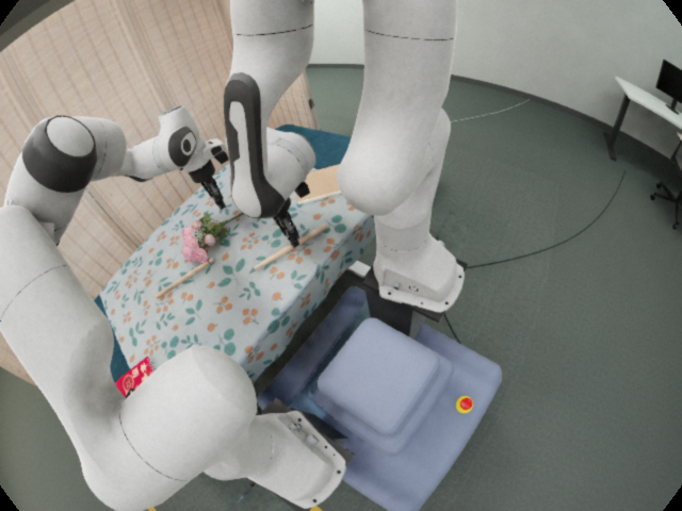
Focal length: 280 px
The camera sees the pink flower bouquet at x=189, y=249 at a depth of 791 mm.
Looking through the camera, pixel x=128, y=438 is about 167 mm away.
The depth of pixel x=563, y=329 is 1143 mm.
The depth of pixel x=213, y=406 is 200 mm.
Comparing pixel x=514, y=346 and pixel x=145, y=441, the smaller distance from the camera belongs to pixel x=145, y=441.
